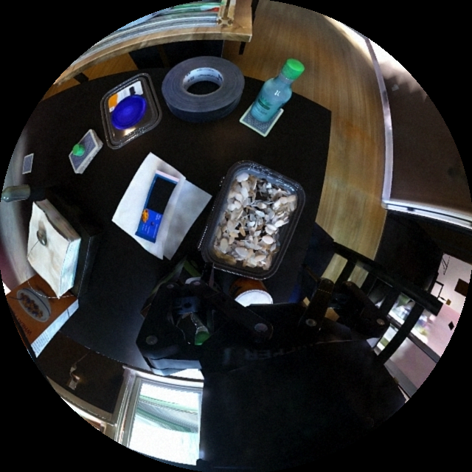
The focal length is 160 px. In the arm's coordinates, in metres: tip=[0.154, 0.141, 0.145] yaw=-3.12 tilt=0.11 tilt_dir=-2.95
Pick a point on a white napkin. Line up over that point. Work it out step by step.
White napkin: pixel (186, 206)
Where the gripper would land: (238, 236)
Offset right in the picture ≈ -0.098 m
Offset up in the picture ≈ 0.049 m
Picture right, in the arm's axes = (cos(yaw), sin(yaw)) = (cos(-3.12), sin(-3.12)) = (-1.000, -0.022)
Picture up, in the arm's axes = (-sin(yaw), cos(yaw)) = (0.022, -1.000)
Move = offset right · picture right + offset up · picture up = -0.098 · (-1.000, -0.022) + 0.049 · (0.022, -1.000) = (0.099, -0.047) m
New position = tip + move = (0.154, 0.141) + (0.099, -0.047) = (0.253, 0.094) m
Length of the move = √(0.099² + (-0.047)²) = 0.110 m
Lined up before moving (within 0.02 m)? 0.110 ≥ 0.02, so no
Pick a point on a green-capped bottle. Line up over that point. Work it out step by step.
Green-capped bottle: pixel (268, 106)
Where the gripper would land: (238, 236)
Offset right in the picture ≈ 0.035 m
Offset up in the picture ≈ 0.230 m
Picture right, in the arm's axes = (cos(yaw), sin(yaw)) = (cos(-3.12), sin(-3.12)) = (-1.000, -0.022)
Picture up, in the arm's axes = (-sin(yaw), cos(yaw)) = (0.022, -1.000)
Move = offset right · picture right + offset up · picture up = 0.035 · (-1.000, -0.022) + 0.230 · (0.022, -1.000) = (-0.030, -0.231) m
New position = tip + move = (0.154, 0.141) + (-0.030, -0.231) = (0.124, -0.090) m
Length of the move = √((-0.030)² + (-0.231)²) = 0.233 m
Lined up before moving (within 0.02 m)? 0.233 ≥ 0.02, so no
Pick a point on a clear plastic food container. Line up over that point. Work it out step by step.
Clear plastic food container: pixel (257, 198)
Where the gripper would land: (238, 236)
Offset right in the picture ≈ 0.032 m
Offset up in the picture ≈ 0.068 m
Picture right, in the arm's axes = (cos(yaw), sin(yaw)) = (cos(-3.12), sin(-3.12)) = (-1.000, -0.022)
Picture up, in the arm's axes = (-sin(yaw), cos(yaw)) = (0.022, -1.000)
Move = offset right · picture right + offset up · picture up = 0.032 · (-1.000, -0.022) + 0.068 · (0.022, -1.000) = (-0.031, -0.069) m
New position = tip + move = (0.154, 0.141) + (-0.031, -0.069) = (0.123, 0.072) m
Length of the move = √((-0.031)² + (-0.069)²) = 0.076 m
Lined up before moving (within 0.02 m)? 0.076 ≥ 0.02, so no
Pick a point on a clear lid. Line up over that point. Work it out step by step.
Clear lid: pixel (150, 110)
Where the gripper would land: (238, 236)
Offset right in the picture ≈ -0.189 m
Offset up in the picture ≈ 0.259 m
Picture right, in the arm's axes = (cos(yaw), sin(yaw)) = (cos(-3.12), sin(-3.12)) = (-1.000, -0.022)
Picture up, in the arm's axes = (-sin(yaw), cos(yaw)) = (0.022, -1.000)
Move = offset right · picture right + offset up · picture up = -0.189 · (-1.000, -0.022) + 0.259 · (0.022, -1.000) = (0.195, -0.255) m
New position = tip + move = (0.154, 0.141) + (0.195, -0.255) = (0.349, -0.114) m
Length of the move = √(0.195² + (-0.255)²) = 0.321 m
Lined up before moving (within 0.02 m)? 0.321 ≥ 0.02, so no
